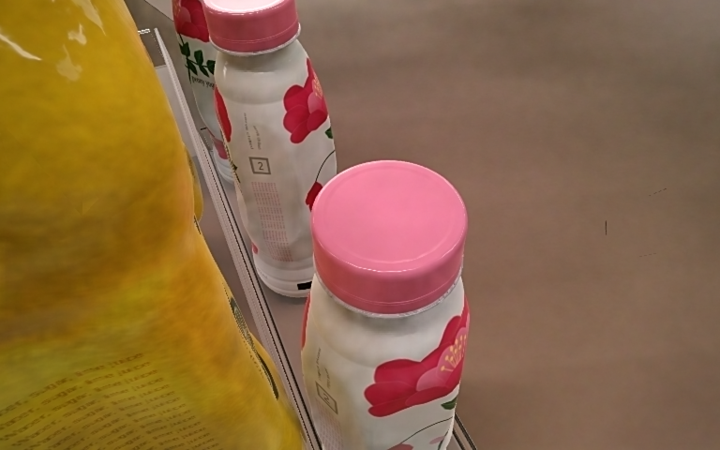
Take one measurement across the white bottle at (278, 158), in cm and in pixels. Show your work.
Real size ≈ 5.7 cm
Endpoints: (231, 170), (334, 146)
Apparent size = sqrt((334 - 231)^2 + (170 - 146)^2) = 106 px
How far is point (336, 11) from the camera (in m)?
0.63
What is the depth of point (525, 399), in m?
0.29
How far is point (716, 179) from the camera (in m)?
0.40
